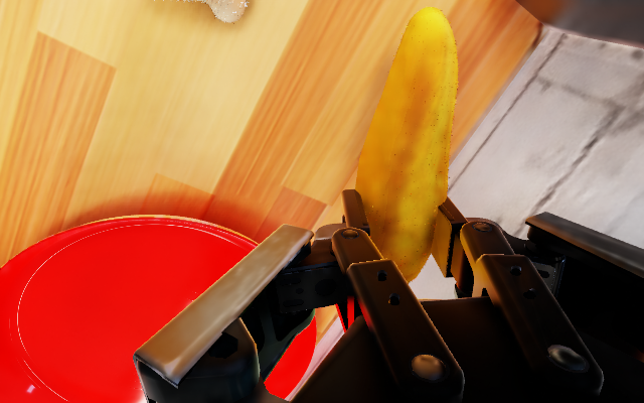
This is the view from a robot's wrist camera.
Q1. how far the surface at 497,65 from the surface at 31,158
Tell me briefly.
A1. Measured in 3D, the distance from the surface at 497,65 to the surface at 31,158 is 23.0 cm.

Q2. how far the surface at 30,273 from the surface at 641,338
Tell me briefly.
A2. Measured in 3D, the distance from the surface at 30,273 to the surface at 641,338 is 25.6 cm.

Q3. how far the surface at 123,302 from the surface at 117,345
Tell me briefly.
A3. Measured in 3D, the distance from the surface at 123,302 to the surface at 117,345 is 3.5 cm.

